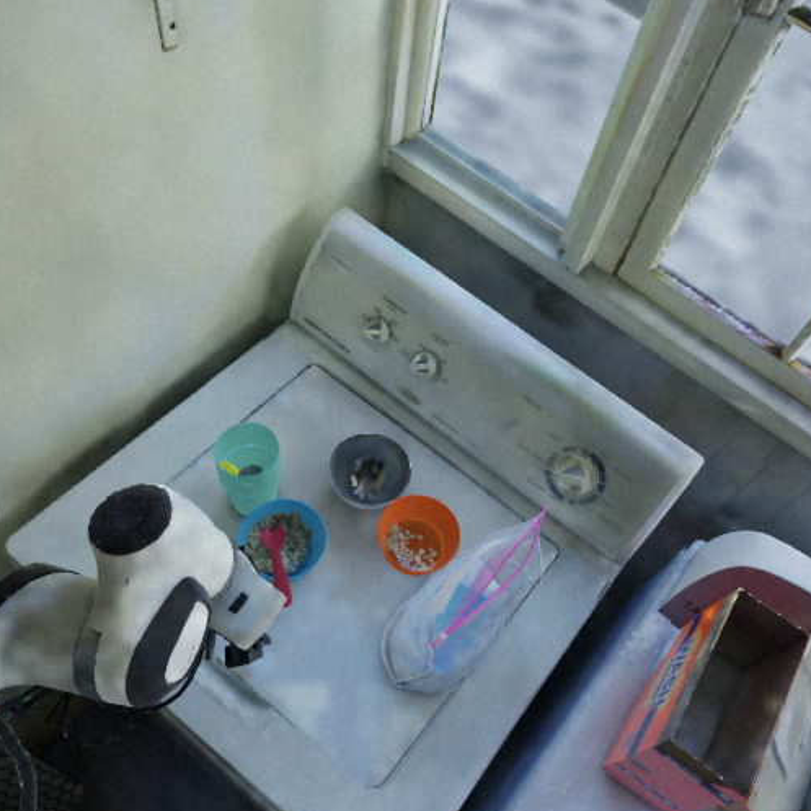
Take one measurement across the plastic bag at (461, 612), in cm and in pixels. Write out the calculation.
True span ≈ 27.4 cm
Endpoints: (391, 679), (538, 540)
Apparent span = √((538 − 391)² + (679 − 540)²) = 202 px
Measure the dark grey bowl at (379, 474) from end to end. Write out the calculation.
True span ≈ 12.3 cm
Endpoints: (327, 470), (411, 470)
Apparent span = 411 − 327 = 84 px
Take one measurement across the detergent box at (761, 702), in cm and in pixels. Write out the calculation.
True span ≈ 24.0 cm
Endpoints: (710, 807), (799, 628)
Apparent span = √((799 − 710)² + (807 − 628)²) = 200 px
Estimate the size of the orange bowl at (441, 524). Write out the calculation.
True span ≈ 11.6 cm
Endpoints: (383, 551), (455, 515)
Apparent span = √((455 − 383)² + (551 − 515)²) = 80 px
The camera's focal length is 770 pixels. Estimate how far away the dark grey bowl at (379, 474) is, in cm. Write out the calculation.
Distance from the camera = focal length × true span ÷ apparent span = 770 × 12.3 ÷ 84 = 112.8 cm
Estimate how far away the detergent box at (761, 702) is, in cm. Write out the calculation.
Distance from the camera = focal length × true span ÷ apparent span = 770 × 24.0 ÷ 200 = 92.4 cm
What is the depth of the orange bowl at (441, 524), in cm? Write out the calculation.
Distance from the camera = focal length × true span ÷ apparent span = 770 × 11.6 ÷ 80 = 111.7 cm
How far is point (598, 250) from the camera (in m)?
1.251
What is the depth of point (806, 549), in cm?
135.6
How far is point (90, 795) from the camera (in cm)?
169.4
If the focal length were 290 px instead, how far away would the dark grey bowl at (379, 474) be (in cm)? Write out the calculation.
Distance from the camera = focal length × true span ÷ apparent span = 290 × 12.3 ÷ 84 = 42.5 cm
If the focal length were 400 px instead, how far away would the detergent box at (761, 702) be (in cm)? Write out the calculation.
Distance from the camera = focal length × true span ÷ apparent span = 400 × 24.0 ÷ 200 = 48.0 cm
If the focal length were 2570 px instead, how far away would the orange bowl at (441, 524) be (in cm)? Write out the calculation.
Distance from the camera = focal length × true span ÷ apparent span = 2570 × 11.6 ÷ 80 = 372.6 cm
